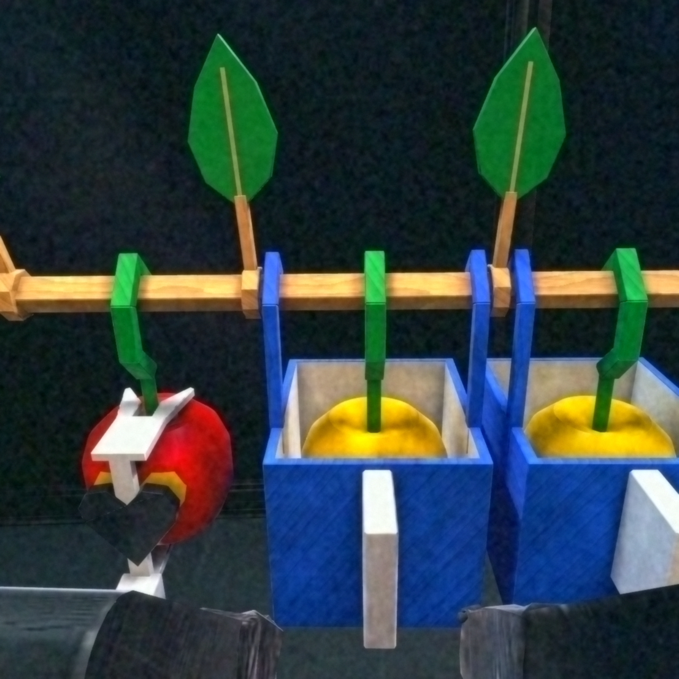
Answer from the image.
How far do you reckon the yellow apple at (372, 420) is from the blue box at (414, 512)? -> about 33 millimetres
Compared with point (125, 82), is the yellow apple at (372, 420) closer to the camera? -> yes
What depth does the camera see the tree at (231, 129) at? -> about 159 millimetres
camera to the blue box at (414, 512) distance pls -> about 164 millimetres
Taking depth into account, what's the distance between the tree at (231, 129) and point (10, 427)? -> about 361 millimetres
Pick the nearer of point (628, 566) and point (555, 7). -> point (628, 566)
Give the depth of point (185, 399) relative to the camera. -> about 192 millimetres
